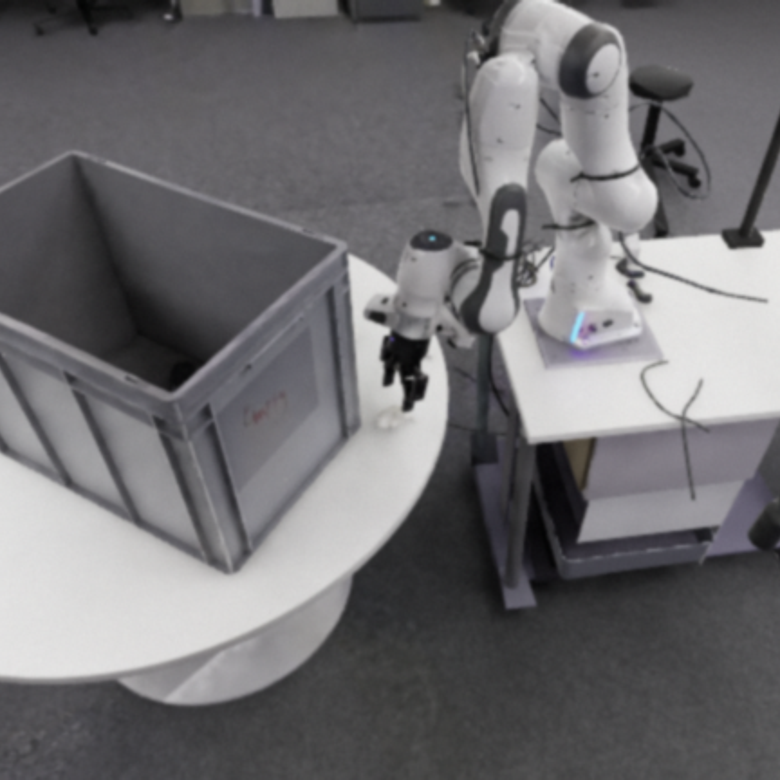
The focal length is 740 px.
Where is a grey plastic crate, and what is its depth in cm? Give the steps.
Location: (69, 284)
Endpoints: (42, 474), (195, 191)
Apparent span = sqrt((195 - 42)^2 + (474 - 191)^2) = 322 px
Actual span: about 58.4 cm
Distance from the camera = focal length * actual span / apparent span = 740 * 58.4 / 322 = 134.2 cm
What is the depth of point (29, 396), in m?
1.165
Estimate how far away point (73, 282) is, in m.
1.429
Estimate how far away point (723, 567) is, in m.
2.081
